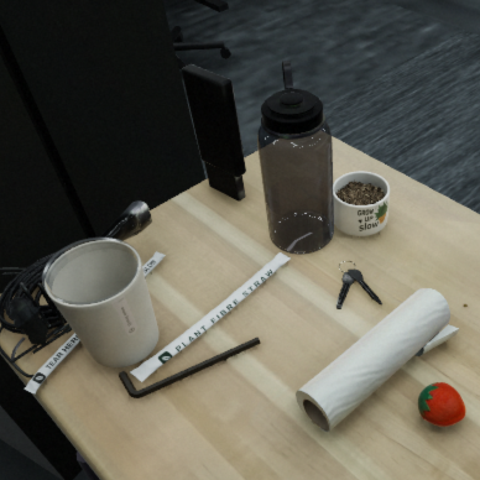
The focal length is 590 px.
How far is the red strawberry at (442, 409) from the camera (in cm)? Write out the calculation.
Real size: about 4.5 cm
Endpoints: (430, 384), (450, 425)
Size in pixels = sqrt((450 - 430)^2 + (425 - 384)^2) = 46 px
Depth = focal length * real size / size in pixels = 590 * 4.5 / 46 = 57.7 cm
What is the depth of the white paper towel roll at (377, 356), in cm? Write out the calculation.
Real size: about 20.2 cm
Endpoints: (304, 413), (447, 304)
Size in pixels = sqrt((447 - 304)^2 + (413 - 304)^2) = 180 px
Depth = focal length * real size / size in pixels = 590 * 20.2 / 180 = 66.2 cm
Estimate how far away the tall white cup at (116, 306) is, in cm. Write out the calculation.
Real size: about 14.9 cm
Endpoints: (72, 243), (149, 354)
Size in pixels = sqrt((149 - 72)^2 + (354 - 243)^2) = 135 px
Depth = focal length * real size / size in pixels = 590 * 14.9 / 135 = 65.1 cm
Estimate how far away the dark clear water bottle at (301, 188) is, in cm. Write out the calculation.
Real size: about 8.7 cm
Endpoints: (263, 191), (332, 187)
Size in pixels = sqrt((332 - 263)^2 + (191 - 187)^2) = 69 px
Depth = focal length * real size / size in pixels = 590 * 8.7 / 69 = 74.4 cm
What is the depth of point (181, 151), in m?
1.54
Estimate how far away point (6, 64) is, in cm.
108.3
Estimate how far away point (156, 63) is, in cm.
135.9
